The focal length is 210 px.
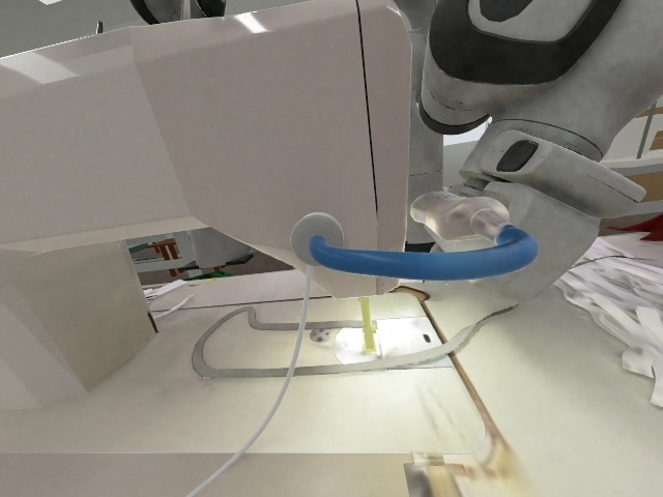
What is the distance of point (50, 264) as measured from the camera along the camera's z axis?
0.181m

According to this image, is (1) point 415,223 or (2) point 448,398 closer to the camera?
(2) point 448,398

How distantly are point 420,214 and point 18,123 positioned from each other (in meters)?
0.229

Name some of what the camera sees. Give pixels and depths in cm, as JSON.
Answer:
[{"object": "machine lamp", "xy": [487, 214], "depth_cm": 8.8}, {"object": "grey strip", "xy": [455, 344], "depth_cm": 18.5}]

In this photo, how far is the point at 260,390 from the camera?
175mm

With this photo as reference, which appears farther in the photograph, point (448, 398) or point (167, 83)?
point (448, 398)

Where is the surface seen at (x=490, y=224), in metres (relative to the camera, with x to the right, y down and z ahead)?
(0.065, -0.010, 0.085)

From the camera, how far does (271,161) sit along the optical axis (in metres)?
0.108

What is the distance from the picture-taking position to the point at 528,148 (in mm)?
141

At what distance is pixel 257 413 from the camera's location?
157 mm

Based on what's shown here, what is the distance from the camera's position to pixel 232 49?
0.094 metres

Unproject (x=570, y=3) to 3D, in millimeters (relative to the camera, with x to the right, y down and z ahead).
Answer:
(148, -152, 130)

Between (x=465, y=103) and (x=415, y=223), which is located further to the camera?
(x=415, y=223)

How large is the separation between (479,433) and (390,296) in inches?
6.24

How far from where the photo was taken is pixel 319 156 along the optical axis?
0.347 ft

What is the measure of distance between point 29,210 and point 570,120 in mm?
362

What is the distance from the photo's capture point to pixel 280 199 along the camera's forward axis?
114mm

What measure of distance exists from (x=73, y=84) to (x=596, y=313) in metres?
0.406
